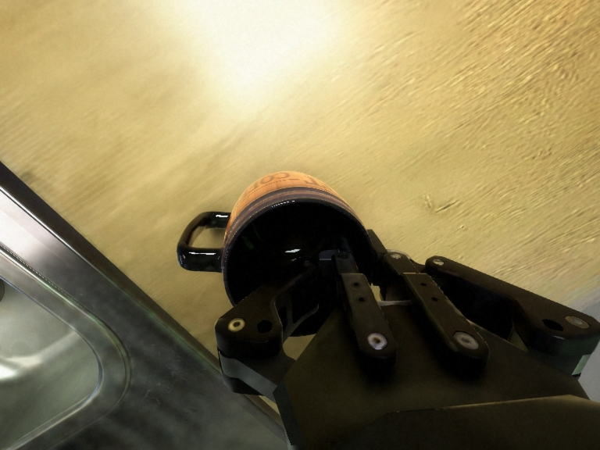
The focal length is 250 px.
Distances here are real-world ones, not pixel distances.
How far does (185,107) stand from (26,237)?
0.183 m

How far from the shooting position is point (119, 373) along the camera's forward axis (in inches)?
10.88

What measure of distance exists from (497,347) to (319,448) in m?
0.064

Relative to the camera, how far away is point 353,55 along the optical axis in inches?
7.69

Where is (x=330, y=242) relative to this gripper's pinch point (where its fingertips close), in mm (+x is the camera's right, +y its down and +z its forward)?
(-8, 4, 55)

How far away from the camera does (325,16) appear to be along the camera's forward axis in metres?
0.184

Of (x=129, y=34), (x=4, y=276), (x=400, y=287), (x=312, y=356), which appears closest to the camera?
(x=312, y=356)

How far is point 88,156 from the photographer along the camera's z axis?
0.195 metres

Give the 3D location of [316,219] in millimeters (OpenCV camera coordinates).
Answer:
(15, -6, 234)

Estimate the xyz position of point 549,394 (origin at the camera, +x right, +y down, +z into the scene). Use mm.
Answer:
(64, 43, 63)

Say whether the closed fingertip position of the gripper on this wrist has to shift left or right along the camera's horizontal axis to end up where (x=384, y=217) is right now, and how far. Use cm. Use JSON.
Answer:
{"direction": "right", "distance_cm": 5.1}

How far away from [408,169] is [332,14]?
0.141 m

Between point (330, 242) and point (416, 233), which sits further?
point (416, 233)

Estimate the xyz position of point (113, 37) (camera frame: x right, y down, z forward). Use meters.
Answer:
(-0.130, -0.131, 0.171)

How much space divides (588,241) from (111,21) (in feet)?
1.720

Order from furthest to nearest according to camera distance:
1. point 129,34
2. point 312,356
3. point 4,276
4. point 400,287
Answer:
point 4,276
point 129,34
point 400,287
point 312,356

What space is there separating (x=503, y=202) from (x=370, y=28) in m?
0.220

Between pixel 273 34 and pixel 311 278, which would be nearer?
pixel 311 278

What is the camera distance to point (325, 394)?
64 mm

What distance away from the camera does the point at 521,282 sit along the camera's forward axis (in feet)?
1.012

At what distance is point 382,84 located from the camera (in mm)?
206

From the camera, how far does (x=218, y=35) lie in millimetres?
179

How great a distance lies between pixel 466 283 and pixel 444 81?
189mm

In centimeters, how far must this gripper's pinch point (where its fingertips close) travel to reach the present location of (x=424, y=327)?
9.1

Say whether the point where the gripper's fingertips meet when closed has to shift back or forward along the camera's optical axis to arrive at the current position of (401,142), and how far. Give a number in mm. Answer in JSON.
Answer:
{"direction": "forward", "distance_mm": 53}

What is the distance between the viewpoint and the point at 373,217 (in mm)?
248

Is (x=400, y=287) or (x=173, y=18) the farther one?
(x=173, y=18)
